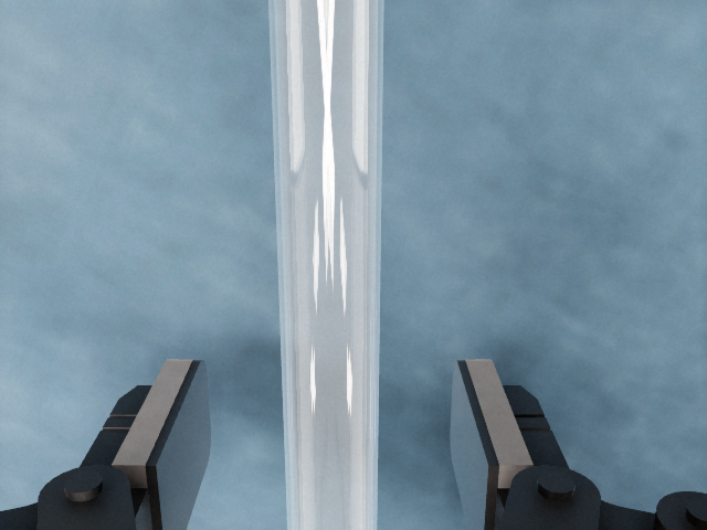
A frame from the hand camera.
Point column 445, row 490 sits 18.2 cm from the camera.
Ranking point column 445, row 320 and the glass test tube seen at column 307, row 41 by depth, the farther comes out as point column 445, row 320.
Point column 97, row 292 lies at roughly 16.4 cm from the camera.
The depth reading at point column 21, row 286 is 16.3 cm.
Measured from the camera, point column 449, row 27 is 14.5 cm away.
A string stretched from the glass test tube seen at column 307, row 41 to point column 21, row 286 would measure 8.2 cm.
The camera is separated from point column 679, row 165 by 15.5 cm.
